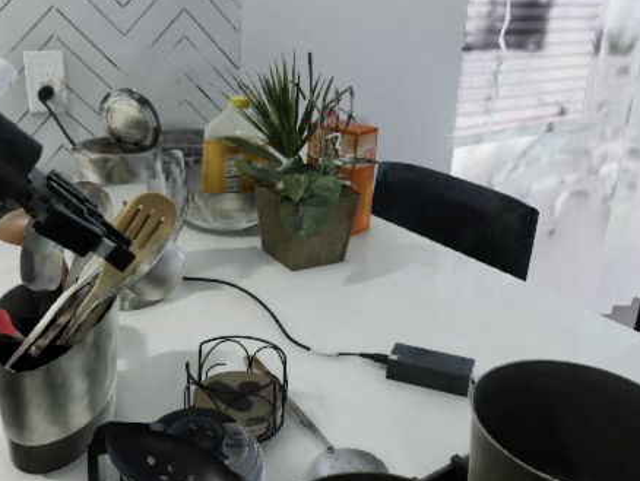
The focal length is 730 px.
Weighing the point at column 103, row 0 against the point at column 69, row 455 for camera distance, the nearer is the point at column 69, row 455.
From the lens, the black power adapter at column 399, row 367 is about 956 mm away.
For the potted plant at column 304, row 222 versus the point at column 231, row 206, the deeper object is the point at column 231, row 206.
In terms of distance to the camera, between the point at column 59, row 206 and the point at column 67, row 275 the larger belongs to the point at column 67, row 275.
